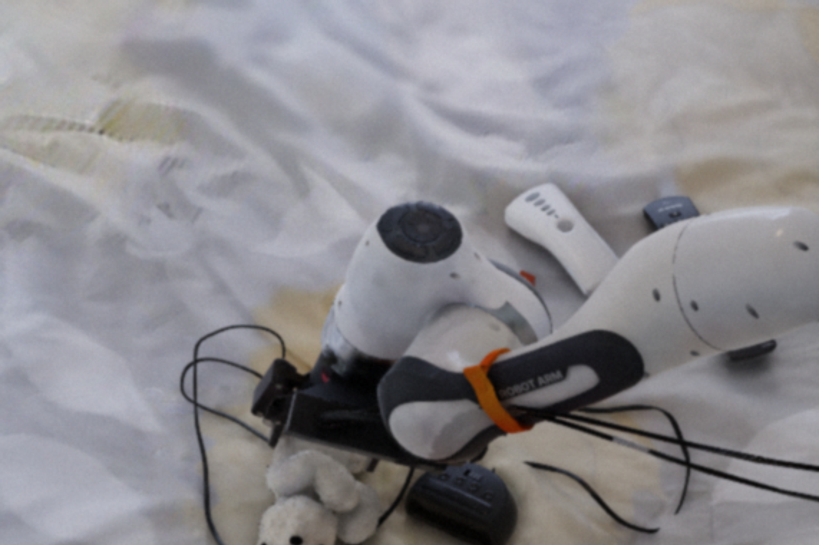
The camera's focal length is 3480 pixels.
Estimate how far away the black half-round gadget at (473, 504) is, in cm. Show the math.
Real span: about 9.9 cm
Opposite edges: (418, 479), (517, 524)
Span in the image = sqrt((517 - 418)^2 + (524 - 479)^2) = 109 px
Depth = focal length * real span / span in the image = 3480 * 9.9 / 109 = 316.1 cm
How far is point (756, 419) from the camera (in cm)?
325.5
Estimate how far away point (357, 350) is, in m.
2.962
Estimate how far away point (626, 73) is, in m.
3.543
